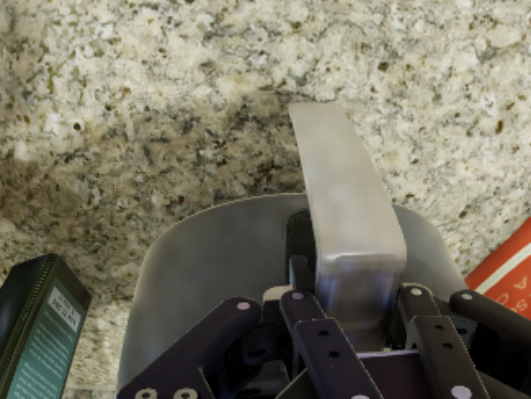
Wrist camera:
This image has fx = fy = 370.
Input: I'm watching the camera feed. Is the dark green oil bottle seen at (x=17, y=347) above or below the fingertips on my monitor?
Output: In the image, the dark green oil bottle seen at (x=17, y=347) is below the fingertips.
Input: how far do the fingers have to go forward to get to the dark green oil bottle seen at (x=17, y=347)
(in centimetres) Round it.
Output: About 4 cm, forward only.
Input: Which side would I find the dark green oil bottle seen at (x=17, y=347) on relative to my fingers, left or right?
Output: Going by the photo, left.
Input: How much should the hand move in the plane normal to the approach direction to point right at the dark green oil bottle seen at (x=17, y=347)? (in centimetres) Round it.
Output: It's 22 cm left and 8 cm down.
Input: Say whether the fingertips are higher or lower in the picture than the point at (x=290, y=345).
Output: In the picture, the fingertips appear higher than the point at (x=290, y=345).
